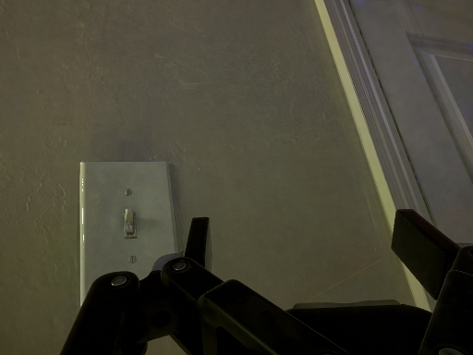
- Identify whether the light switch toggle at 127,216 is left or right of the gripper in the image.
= left
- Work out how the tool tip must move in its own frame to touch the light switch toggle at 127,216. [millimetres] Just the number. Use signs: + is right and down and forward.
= -122, 50, 111
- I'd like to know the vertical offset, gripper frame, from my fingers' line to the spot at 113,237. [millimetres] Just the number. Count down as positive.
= 66
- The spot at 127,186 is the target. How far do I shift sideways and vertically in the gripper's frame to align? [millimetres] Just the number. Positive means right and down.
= -128, 32
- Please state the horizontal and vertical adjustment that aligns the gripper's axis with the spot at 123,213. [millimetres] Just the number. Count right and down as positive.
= -129, 51
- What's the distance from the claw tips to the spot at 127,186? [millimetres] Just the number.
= 191
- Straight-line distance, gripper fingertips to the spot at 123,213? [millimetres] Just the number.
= 184
